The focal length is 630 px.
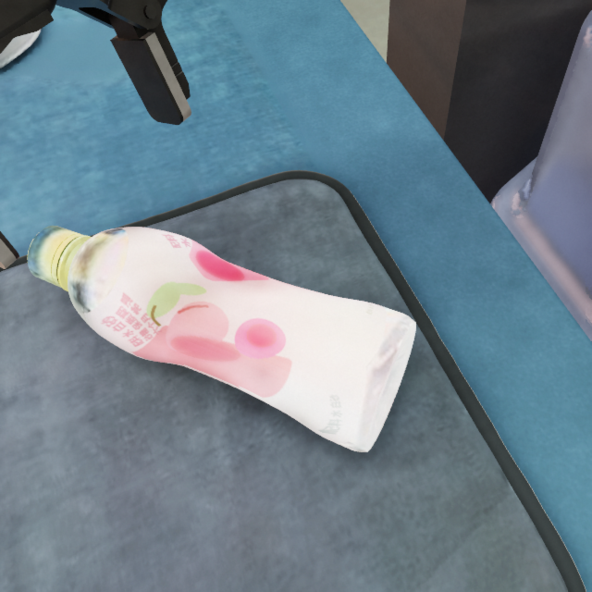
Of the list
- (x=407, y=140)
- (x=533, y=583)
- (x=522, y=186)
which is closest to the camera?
(x=533, y=583)

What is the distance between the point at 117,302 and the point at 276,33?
300mm

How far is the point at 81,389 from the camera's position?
0.330 metres

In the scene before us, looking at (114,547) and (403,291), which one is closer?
(114,547)

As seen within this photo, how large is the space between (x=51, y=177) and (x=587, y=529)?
0.376m

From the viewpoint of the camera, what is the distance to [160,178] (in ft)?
1.374

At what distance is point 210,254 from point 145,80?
86 millimetres

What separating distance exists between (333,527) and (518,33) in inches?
18.88

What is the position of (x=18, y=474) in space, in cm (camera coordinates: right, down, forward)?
(-13.4, 8.7, 30.7)

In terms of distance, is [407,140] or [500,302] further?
[407,140]

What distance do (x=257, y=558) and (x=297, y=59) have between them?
355 mm

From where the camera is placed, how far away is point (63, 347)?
345 mm

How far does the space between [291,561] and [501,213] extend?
18.36 inches

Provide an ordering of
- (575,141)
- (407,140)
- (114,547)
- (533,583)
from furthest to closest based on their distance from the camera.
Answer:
(575,141) → (407,140) → (114,547) → (533,583)

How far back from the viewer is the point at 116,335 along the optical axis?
11.82 inches

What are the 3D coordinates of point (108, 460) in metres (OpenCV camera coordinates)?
(-0.091, 0.080, 0.308)

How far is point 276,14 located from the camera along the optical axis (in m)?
0.511

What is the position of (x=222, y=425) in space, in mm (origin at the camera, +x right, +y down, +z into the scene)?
(-36, 64, 313)

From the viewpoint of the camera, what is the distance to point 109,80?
18.90 inches

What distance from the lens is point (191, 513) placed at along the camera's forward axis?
0.291m

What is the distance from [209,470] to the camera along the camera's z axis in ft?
0.988

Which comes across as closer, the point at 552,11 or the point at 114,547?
the point at 114,547

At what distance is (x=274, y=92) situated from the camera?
1.506 ft
